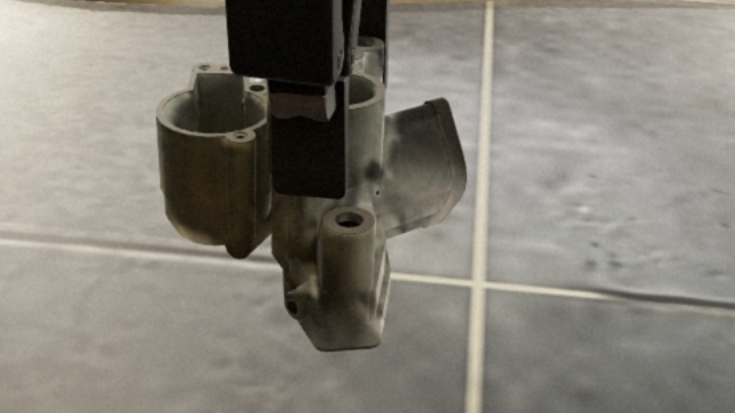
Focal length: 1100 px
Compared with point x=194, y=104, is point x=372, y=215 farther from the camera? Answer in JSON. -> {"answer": false}
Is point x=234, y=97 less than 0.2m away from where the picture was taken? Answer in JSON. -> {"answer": false}
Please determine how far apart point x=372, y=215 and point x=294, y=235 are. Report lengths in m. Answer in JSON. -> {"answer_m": 0.031}
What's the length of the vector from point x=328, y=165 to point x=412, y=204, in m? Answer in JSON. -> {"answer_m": 0.048}
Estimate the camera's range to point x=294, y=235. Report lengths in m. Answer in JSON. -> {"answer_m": 0.340}
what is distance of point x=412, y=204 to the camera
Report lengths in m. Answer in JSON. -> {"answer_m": 0.356}
